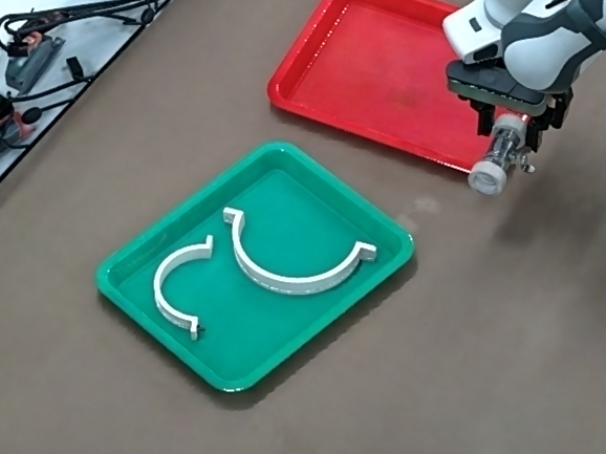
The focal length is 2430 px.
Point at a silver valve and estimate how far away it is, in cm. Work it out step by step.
Pixel: (509, 125)
Edge pixels: (487, 149), (533, 172)
Apparent size = sqrt((533 - 487)^2 + (172 - 149)^2) = 51 px
Physical size: about 6.4 cm
Depth = focal length * physical size / apparent size = 2430 * 6.4 / 51 = 304.9 cm
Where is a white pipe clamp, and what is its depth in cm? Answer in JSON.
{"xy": [188, 324], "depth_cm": 297.6}
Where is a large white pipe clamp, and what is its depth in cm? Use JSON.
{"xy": [283, 288], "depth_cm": 300.6}
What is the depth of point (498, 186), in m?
2.958
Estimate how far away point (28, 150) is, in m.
3.186
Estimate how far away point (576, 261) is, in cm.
304.1
